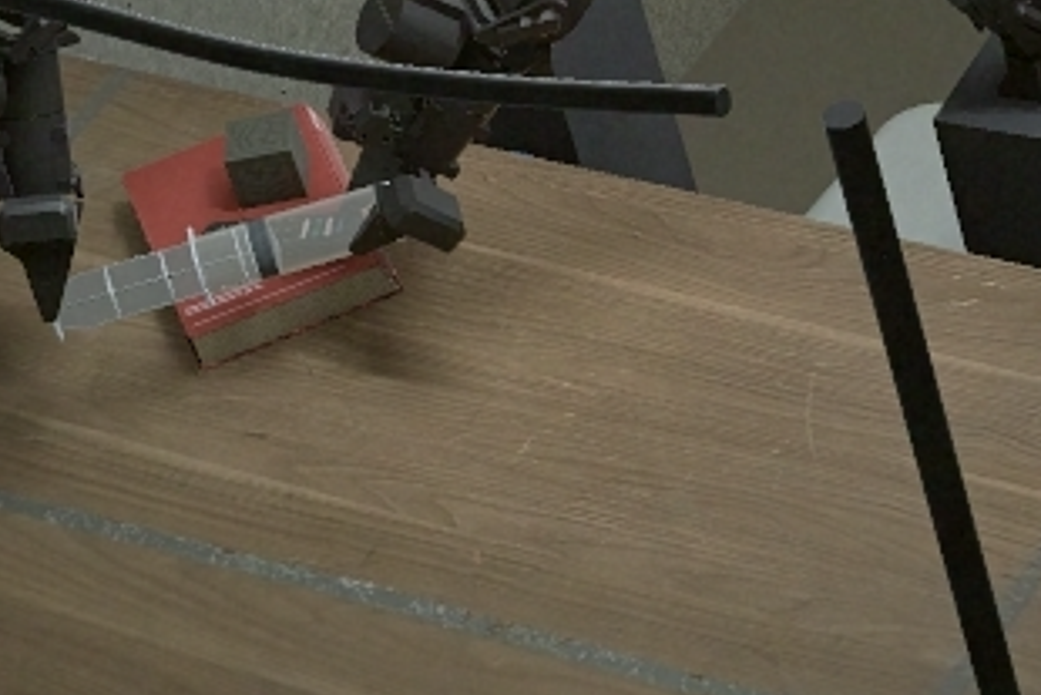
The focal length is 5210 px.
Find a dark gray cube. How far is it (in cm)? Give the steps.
Position in the image: (277, 135)
Edge pixels: (258, 114), (275, 204)
Apparent size = √((275 - 258)² + (204 - 114)²) = 92 px
Real size ≈ 7.4 cm
Distance = focal length · real size / apparent size = 5210 · 7.4 / 92 = 419.1 cm
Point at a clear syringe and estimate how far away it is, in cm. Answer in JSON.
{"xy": [196, 266], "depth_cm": 399.4}
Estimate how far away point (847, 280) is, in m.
3.983
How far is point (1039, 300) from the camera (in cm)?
390.9
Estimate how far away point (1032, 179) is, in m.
4.092
